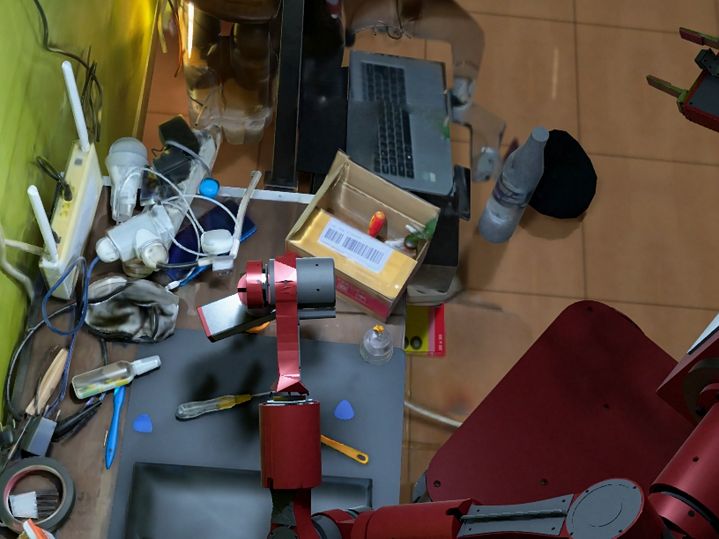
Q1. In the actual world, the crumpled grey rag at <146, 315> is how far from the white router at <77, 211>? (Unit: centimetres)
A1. Somewhere around 18 centimetres.

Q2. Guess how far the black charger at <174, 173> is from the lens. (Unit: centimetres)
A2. Roughly 166 centimetres from the viewpoint.

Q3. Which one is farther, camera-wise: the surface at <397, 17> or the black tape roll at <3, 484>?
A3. The surface at <397, 17> is the more distant one.

